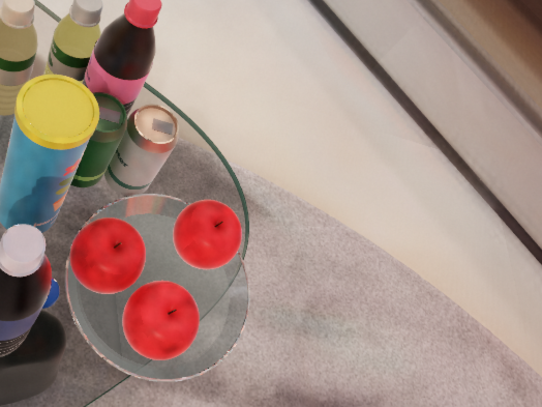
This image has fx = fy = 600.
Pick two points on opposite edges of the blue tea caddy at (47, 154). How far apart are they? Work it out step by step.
Actual span ≈ 6.4 cm
Edge pixels: (8, 147), (80, 161)
Apparent span = √((80 - 8)² + (161 - 147)²) = 73 px
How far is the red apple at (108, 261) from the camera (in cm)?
58.4
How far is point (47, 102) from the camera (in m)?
0.493
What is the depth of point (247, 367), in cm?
106.5
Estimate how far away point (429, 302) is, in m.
1.285
